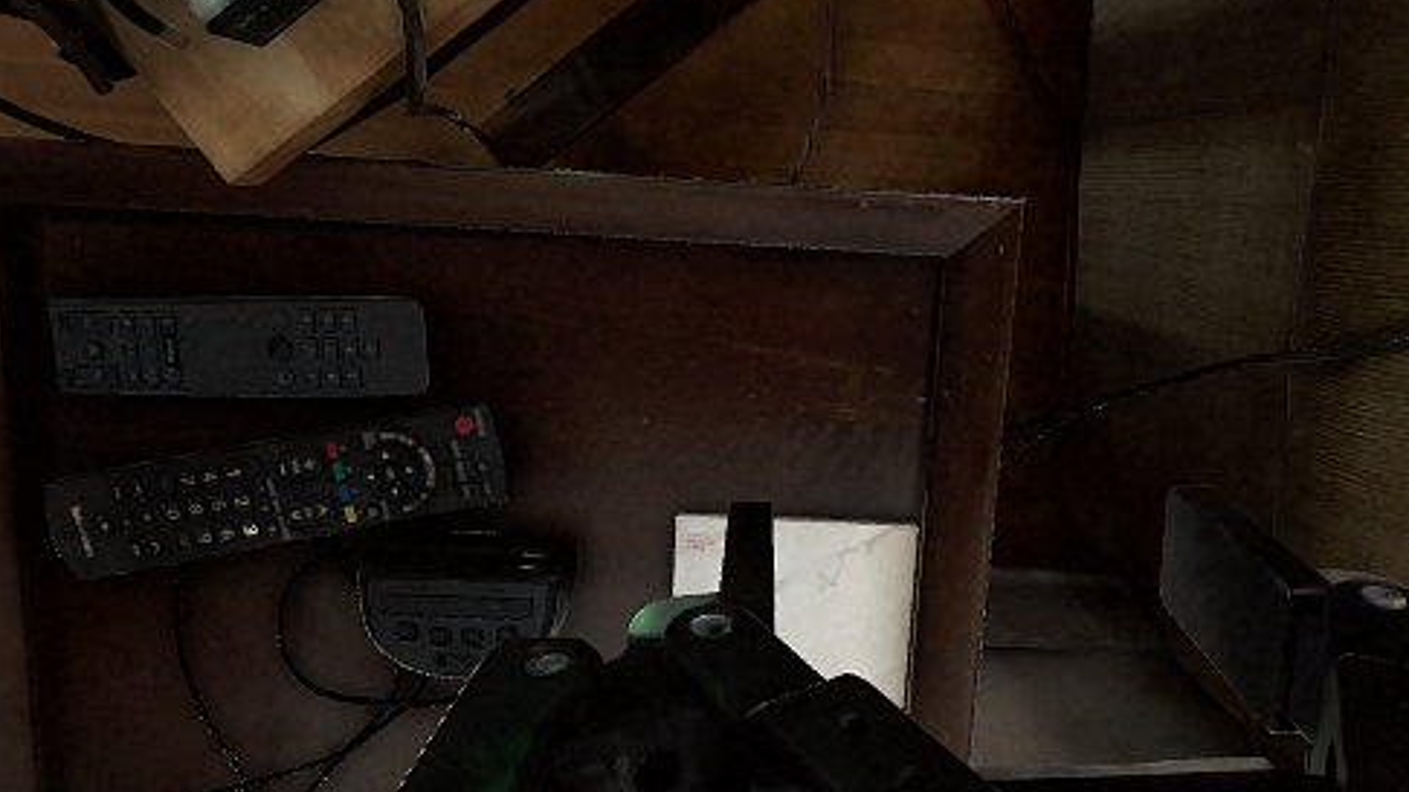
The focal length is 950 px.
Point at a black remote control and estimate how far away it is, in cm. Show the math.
Pixel: (120, 520)
Opposite edges: (49, 533), (507, 448)
Size in the image = sqrt((507 - 49)**2 + (533 - 448)**2) = 466 px
Real size ~ 21.6 cm
Distance = focal length * real size / size in the image = 950 * 21.6 / 466 = 44.0 cm
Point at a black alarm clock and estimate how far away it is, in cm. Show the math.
Pixel: (430, 616)
Opposite edges: (359, 604), (571, 604)
Size in the image = 571 - 359 = 212 px
Real size ~ 9.6 cm
Distance = focal length * real size / size in the image = 950 * 9.6 / 212 = 43.0 cm
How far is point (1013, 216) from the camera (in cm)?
44.3
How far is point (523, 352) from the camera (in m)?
0.470
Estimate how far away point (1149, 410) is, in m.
0.877
